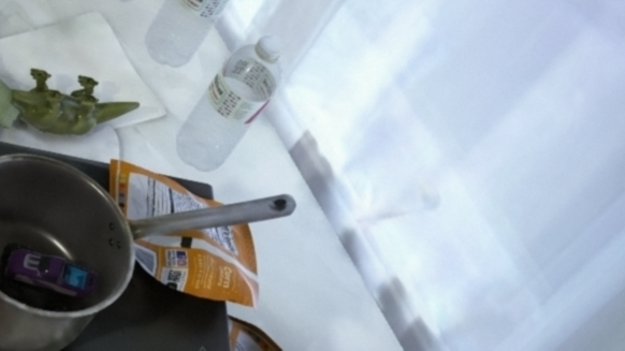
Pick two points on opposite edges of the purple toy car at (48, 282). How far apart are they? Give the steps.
Physical span: about 7.0 cm
Edges: (3, 266), (84, 296)
Apparent span = sqrt((84 - 3)^2 + (296 - 266)^2) = 86 px
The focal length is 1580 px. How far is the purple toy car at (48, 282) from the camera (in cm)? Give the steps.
Depth = focal length * physical span / apparent span = 1580 * 7.0 / 86 = 128.6 cm
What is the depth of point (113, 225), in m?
1.292
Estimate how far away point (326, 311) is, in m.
1.709
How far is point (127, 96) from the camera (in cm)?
178.8
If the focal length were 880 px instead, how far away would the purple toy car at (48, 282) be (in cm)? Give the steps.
Depth = focal length * physical span / apparent span = 880 * 7.0 / 86 = 71.6 cm
